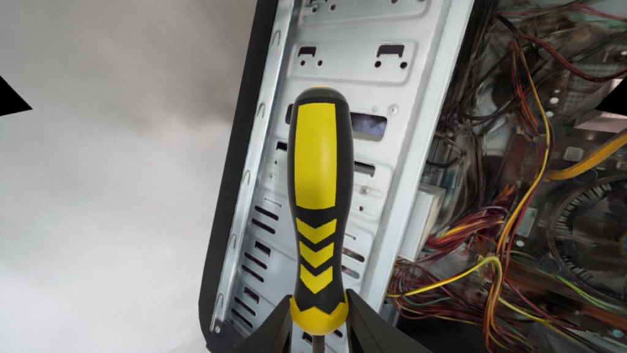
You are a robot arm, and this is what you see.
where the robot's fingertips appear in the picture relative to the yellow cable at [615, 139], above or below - below
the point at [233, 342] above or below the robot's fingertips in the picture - below
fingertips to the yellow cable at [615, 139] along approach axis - 0.06 m
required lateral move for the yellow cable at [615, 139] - right
